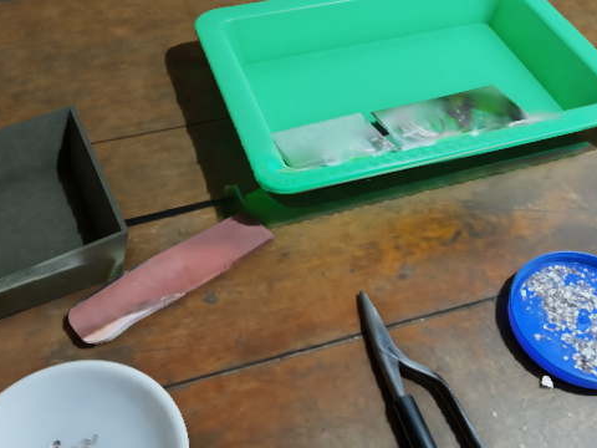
Operator: More than 60 cm between the camera and the pink slab seen at column 146, row 288?
Robot: no
Operator: The blue lid tray seen at column 524, row 327 — depth? Roughly is fine.
Robot: ~36 cm
Operator: camera distance: point column 209, row 361 less than point column 341, row 230?
Robot: yes
Operator: Is point column 81, row 29 nearer the camera than the long nose pliers seen at column 376, row 330, or is it the reverse?
Robot: the long nose pliers seen at column 376, row 330
Operator: Hey, which is nearer the camera, point column 473, row 311 or point column 282, row 112?
Robot: point column 473, row 311
Operator: How far is point column 36, row 377 from where the picture was taken? Roughly is fine.
Robot: ~30 cm
